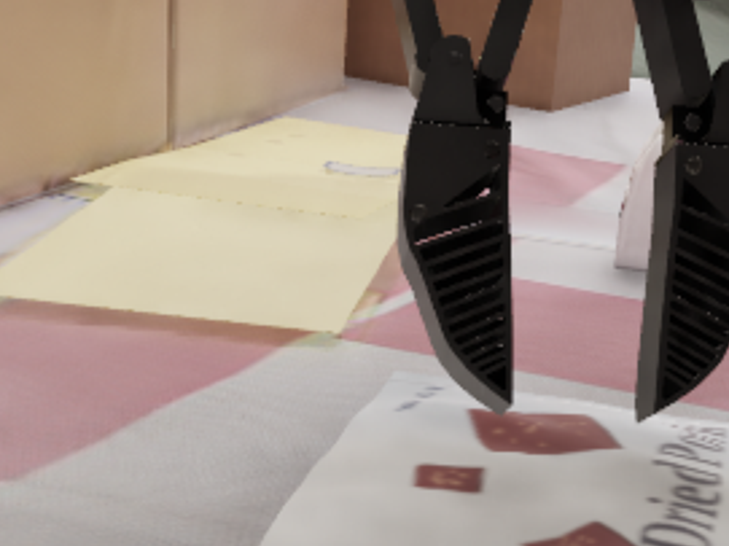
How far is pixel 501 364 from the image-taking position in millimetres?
429

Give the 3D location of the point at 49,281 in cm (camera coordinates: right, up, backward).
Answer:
(-9.7, -0.3, -63.1)

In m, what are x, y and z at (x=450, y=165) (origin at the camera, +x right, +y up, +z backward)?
(0.019, 0.023, -0.437)

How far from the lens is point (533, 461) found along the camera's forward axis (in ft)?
1.551

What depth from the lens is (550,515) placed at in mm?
441

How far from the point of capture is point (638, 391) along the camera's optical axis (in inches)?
17.87

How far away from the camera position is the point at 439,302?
1.447 ft

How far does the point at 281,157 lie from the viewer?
33.37 inches

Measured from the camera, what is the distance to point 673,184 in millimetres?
441

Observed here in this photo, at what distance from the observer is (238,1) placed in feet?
2.930

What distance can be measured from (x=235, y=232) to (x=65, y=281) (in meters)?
0.093

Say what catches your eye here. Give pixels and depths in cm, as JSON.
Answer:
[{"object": "yellow sheet", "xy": [238, 162], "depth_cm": 82.8}]
